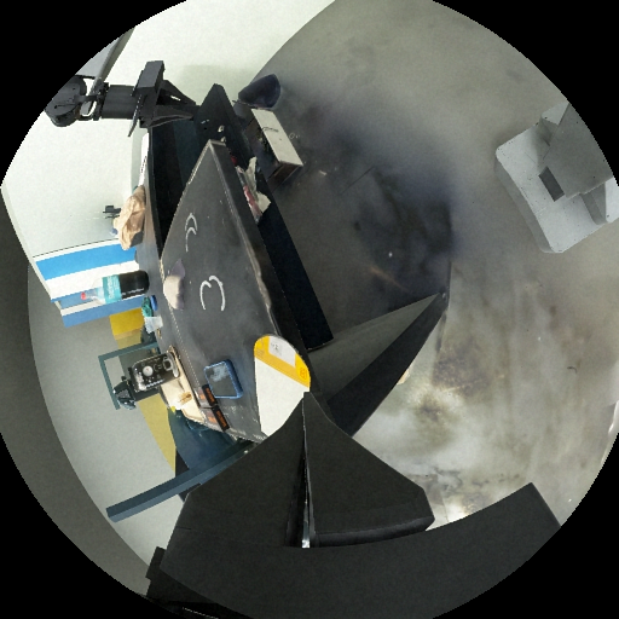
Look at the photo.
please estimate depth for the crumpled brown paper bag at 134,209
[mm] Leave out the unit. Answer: 669
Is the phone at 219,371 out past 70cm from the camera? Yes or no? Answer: No
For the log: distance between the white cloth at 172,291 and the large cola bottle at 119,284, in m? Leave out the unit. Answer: 0.48
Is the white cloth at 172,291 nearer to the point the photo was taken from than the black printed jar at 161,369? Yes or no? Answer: Yes
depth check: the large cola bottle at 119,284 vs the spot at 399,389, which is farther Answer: spot at 399,389
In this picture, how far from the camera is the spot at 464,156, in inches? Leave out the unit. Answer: 32
